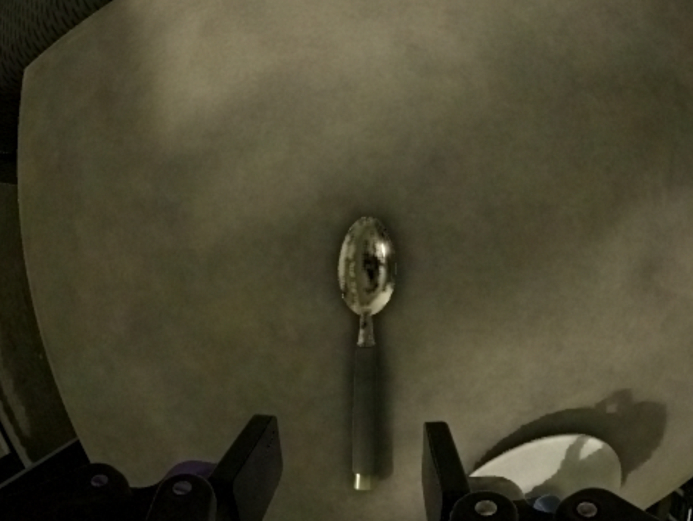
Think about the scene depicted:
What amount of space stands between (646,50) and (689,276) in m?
0.17

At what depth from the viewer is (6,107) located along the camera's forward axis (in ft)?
1.01

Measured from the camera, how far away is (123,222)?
0.21m

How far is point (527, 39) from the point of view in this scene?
0.572ft

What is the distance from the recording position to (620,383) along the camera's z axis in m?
0.18

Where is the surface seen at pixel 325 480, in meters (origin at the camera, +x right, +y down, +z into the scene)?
(-0.017, 0.142, 0.201)

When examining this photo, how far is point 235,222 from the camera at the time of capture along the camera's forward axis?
19.9 cm

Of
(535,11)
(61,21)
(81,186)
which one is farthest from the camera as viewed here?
(61,21)

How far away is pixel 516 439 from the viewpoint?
0.19 meters

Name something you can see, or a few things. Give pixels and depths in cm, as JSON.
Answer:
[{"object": "spoon", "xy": [372, 273], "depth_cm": 19.0}]

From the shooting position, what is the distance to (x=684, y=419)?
17.1 centimetres

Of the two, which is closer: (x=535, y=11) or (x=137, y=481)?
(x=535, y=11)

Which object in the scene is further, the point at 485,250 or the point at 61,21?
the point at 61,21

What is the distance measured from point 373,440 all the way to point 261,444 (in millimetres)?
120

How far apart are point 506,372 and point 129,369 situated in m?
0.25

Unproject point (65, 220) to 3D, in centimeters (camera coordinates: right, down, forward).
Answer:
(-21.7, -2.7, 21.4)

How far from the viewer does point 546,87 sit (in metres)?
0.17

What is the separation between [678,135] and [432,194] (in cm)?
19.9
